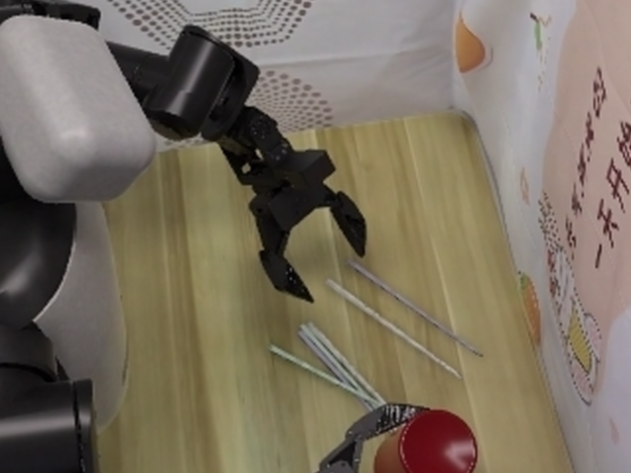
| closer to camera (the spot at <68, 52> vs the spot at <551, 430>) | the spot at <68, 52> |
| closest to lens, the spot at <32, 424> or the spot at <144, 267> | the spot at <32, 424> |
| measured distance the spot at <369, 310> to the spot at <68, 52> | 0.78 m |
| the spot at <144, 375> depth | 1.63 m |
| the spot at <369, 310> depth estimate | 1.66 m |
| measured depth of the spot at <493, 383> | 1.59 m |
